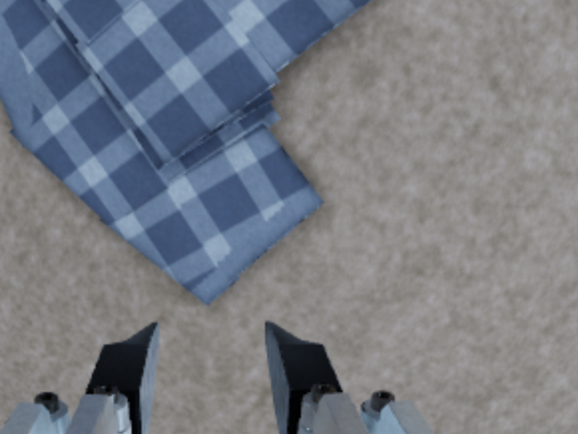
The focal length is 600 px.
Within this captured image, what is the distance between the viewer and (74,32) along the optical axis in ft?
1.012

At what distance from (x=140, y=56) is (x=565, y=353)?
31.3cm

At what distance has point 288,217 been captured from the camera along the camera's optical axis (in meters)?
0.339

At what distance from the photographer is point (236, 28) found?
30.3cm

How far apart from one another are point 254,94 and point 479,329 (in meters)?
0.194

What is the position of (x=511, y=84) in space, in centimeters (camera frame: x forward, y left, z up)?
(31.0, -12.3, 7.2)

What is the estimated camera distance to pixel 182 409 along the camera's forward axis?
1.284 ft

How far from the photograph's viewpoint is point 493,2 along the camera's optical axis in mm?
298

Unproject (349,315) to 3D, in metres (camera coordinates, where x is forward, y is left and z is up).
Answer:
(0.359, -0.037, -0.059)

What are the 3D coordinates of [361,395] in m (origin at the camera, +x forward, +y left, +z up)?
(0.375, -0.049, -0.114)

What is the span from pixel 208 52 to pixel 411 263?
16.5cm

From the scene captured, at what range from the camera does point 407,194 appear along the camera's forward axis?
334 millimetres

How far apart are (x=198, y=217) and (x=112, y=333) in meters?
0.105

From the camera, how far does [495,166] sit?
1.065 ft

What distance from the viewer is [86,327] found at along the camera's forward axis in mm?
379

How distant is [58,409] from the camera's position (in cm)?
11.7
